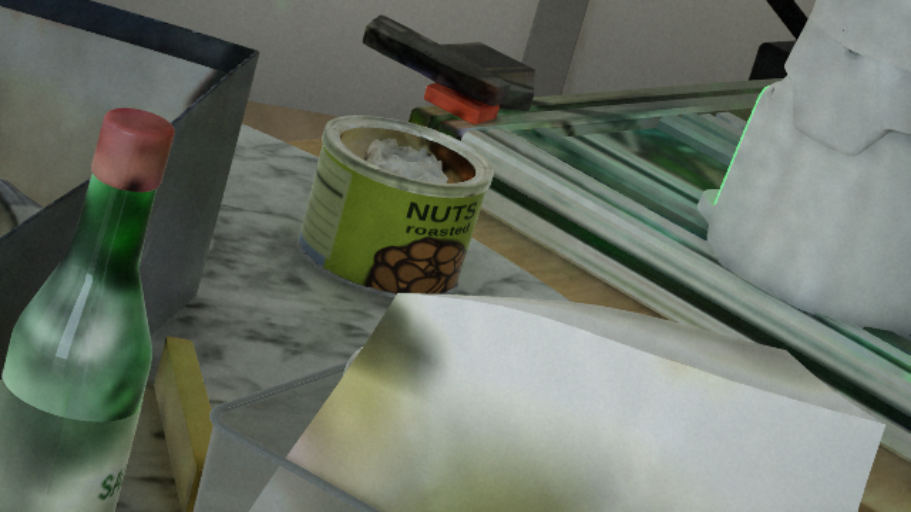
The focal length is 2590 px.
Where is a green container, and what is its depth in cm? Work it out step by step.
Position in the image: (375, 172)
Edge pixels: (311, 185), (473, 231)
Size in pixels = sqrt((473 - 311)^2 + (231 - 185)^2) = 168 px
True size: about 8.2 cm
Depth = focal length * true size / size in pixels = 2590 * 8.2 / 168 = 126.4 cm
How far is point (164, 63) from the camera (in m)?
1.160
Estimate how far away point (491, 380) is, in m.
0.731
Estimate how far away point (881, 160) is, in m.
1.342
